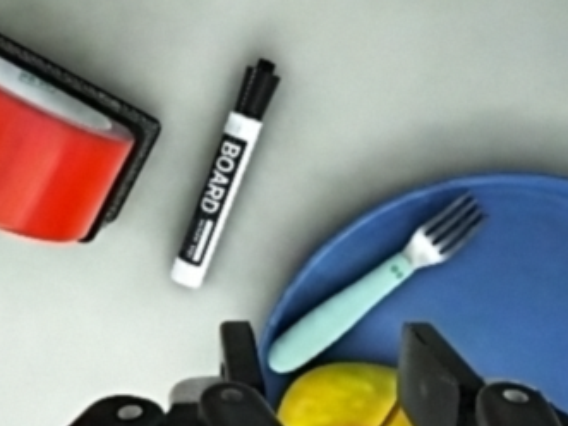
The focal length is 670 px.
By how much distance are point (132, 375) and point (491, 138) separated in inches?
8.96

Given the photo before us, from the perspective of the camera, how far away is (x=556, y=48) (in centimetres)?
35.5

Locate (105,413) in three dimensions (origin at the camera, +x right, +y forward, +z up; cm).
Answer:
(-3.1, 11.2, -3.5)

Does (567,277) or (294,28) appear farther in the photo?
(567,277)

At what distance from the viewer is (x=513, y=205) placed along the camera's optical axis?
363 mm

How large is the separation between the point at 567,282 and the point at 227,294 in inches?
6.92

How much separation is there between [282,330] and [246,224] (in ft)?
0.20

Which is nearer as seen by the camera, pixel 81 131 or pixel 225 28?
pixel 81 131

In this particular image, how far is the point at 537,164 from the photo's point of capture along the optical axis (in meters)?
0.36

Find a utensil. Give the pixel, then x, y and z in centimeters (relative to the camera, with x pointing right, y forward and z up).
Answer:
(361, 298), at (3.9, 35.6, -4.4)

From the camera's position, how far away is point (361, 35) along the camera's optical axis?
1.139 feet

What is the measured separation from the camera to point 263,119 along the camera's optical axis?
35.1 centimetres

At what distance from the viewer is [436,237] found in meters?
0.36

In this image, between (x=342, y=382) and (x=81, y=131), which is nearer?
(x=81, y=131)

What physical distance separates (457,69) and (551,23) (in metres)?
0.05

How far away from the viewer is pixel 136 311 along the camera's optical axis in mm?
364

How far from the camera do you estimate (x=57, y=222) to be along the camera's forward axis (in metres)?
0.26

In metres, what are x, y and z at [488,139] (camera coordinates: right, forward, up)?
(0.101, 0.360, 0.036)
